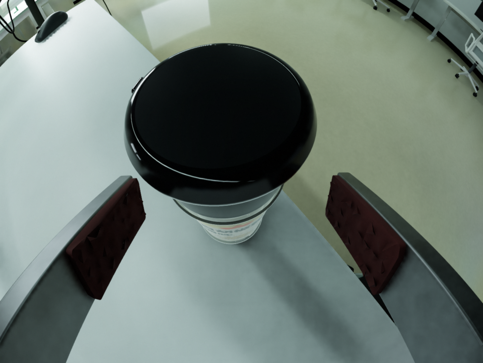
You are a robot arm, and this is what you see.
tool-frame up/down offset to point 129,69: Up: 7.0 centimetres
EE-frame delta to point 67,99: Left: 19.7 centimetres / up: 4.9 centimetres / forward: 14.6 centimetres
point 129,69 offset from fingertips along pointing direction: 16.6 centimetres
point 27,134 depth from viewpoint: 16.6 centimetres
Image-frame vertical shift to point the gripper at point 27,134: Up
